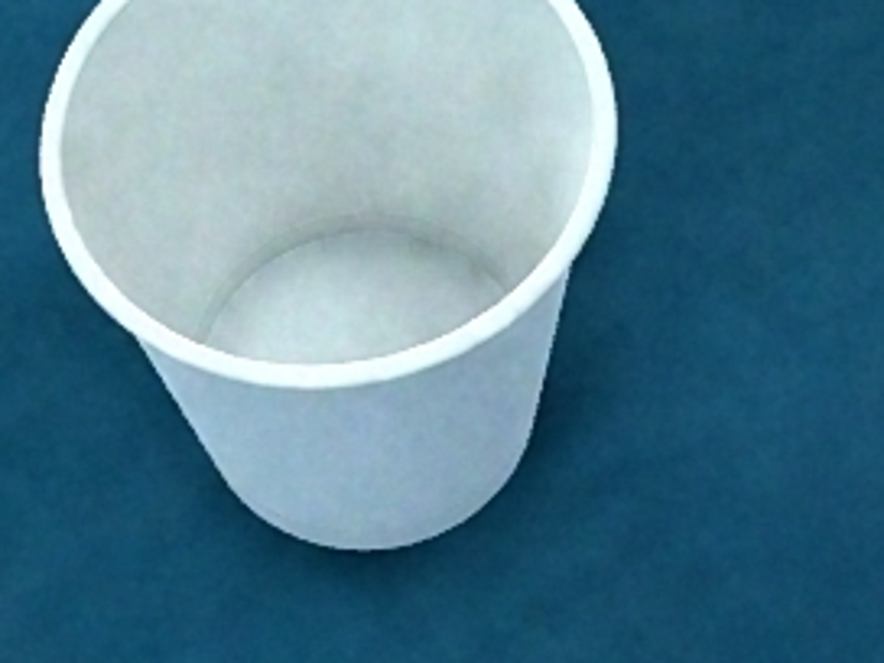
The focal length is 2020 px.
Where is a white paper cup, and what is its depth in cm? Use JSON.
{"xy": [326, 274], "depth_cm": 33.5}
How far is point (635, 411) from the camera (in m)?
0.323
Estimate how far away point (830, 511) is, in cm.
31.2
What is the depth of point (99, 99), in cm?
27.5
